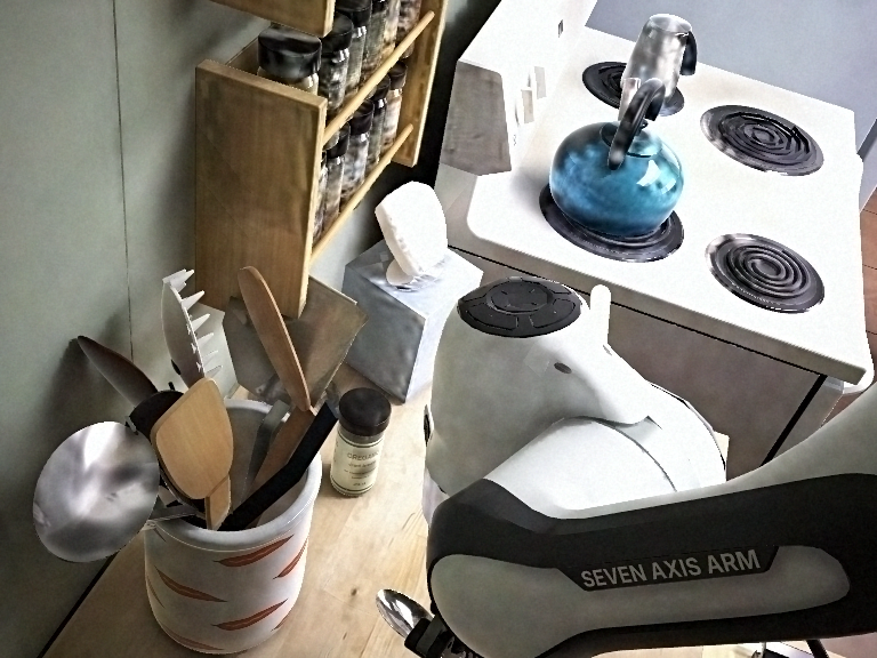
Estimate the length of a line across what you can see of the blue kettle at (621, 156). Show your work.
Actual size ≈ 17.3 cm
Edges: (589, 123), (673, 209)
Size in pixels = sqrt((673 - 589)^2 + (209 - 123)^2) = 120 px
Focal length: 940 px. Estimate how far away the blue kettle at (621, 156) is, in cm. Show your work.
Distance from the camera = focal length * actual size / size in pixels = 940 * 17.3 / 120 = 135.5 cm
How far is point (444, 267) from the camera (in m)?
1.020
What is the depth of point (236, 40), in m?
0.725
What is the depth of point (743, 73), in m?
1.880
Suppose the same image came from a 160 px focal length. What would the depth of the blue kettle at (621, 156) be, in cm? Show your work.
Distance from the camera = focal length * actual size / size in pixels = 160 * 17.3 / 120 = 23.1 cm
